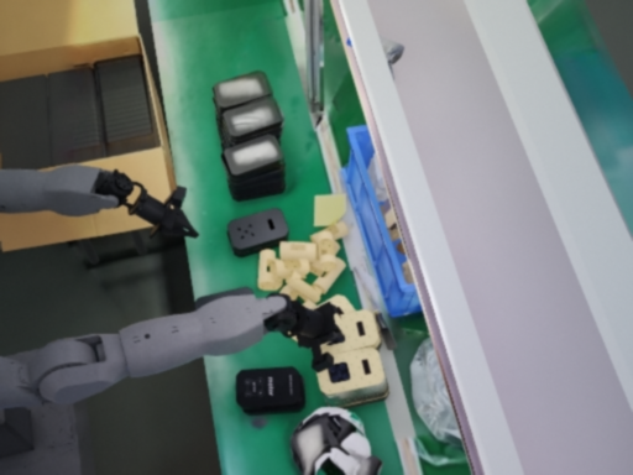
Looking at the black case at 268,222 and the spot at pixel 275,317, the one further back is the black case at 268,222.
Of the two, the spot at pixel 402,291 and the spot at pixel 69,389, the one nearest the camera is the spot at pixel 69,389.
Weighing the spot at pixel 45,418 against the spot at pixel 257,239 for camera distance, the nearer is the spot at pixel 257,239.
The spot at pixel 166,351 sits 1.64 m from the camera.
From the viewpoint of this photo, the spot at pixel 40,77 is 2.40 m away.
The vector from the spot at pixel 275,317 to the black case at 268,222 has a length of 0.52 m.
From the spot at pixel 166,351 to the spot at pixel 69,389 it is 0.19 m.
